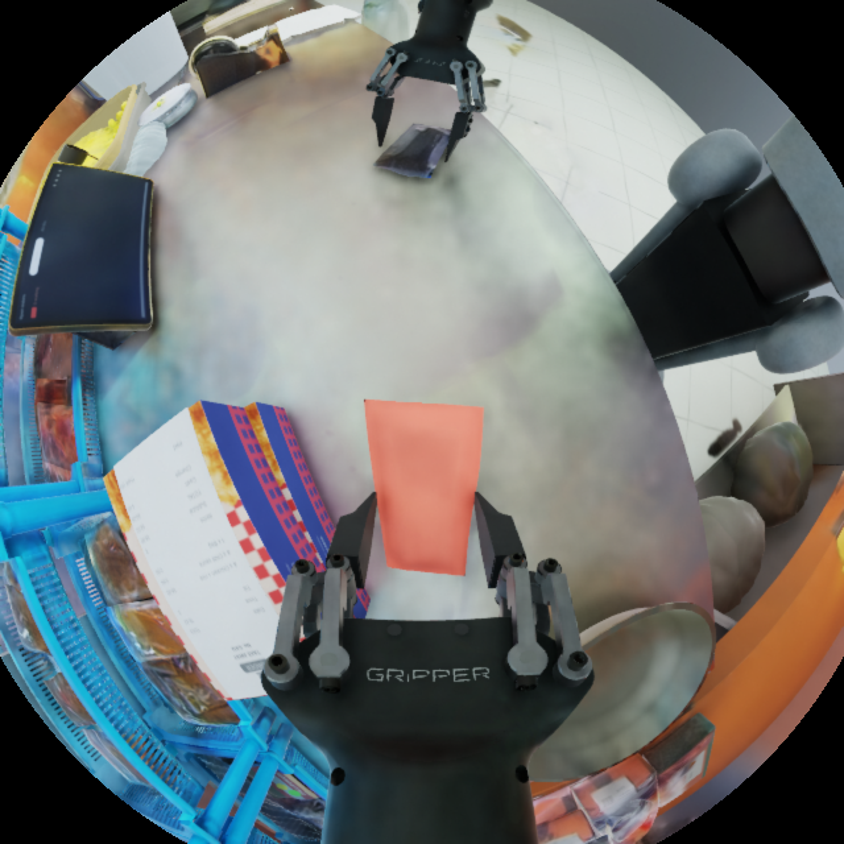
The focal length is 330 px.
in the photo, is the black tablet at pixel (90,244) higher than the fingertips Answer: Yes.
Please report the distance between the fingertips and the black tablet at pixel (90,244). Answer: 0.426 m.
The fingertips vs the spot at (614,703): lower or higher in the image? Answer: Higher.
